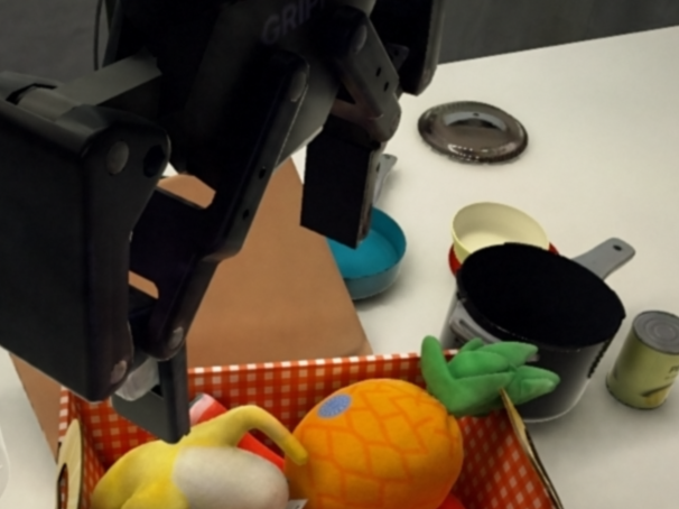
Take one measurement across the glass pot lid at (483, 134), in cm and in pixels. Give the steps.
True size: about 11.5 cm
Edges: (419, 118), (527, 145)
Size in pixels = sqrt((527 - 419)^2 + (145 - 118)^2) = 111 px
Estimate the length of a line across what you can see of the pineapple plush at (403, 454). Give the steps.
True size: about 8.1 cm
Edges: (350, 385), (441, 503)
Size in pixels = sqrt((441 - 350)^2 + (503 - 385)^2) = 149 px
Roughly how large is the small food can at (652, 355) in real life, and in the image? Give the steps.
True size: about 7.5 cm
Edges: (627, 406), (674, 314)
Size in pixels = sqrt((674 - 627)^2 + (406 - 314)^2) = 103 px
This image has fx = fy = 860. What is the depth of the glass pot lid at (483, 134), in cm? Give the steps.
Distance = focal length * true size / size in pixels = 860 * 11.5 / 111 = 89.1 cm
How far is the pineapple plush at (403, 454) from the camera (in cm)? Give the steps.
Distance = focal length * true size / size in pixels = 860 * 8.1 / 149 = 46.8 cm
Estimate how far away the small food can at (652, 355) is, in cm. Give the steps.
Distance = focal length * true size / size in pixels = 860 * 7.5 / 103 = 62.6 cm
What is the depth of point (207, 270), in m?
0.182
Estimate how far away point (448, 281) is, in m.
0.734
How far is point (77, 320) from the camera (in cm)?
15.2
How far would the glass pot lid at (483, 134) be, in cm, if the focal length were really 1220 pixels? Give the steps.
Distance = focal length * true size / size in pixels = 1220 * 11.5 / 111 = 126.4 cm
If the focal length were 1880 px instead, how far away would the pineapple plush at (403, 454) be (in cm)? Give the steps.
Distance = focal length * true size / size in pixels = 1880 * 8.1 / 149 = 102.2 cm
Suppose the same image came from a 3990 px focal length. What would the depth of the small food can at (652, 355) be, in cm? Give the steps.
Distance = focal length * true size / size in pixels = 3990 * 7.5 / 103 = 290.5 cm
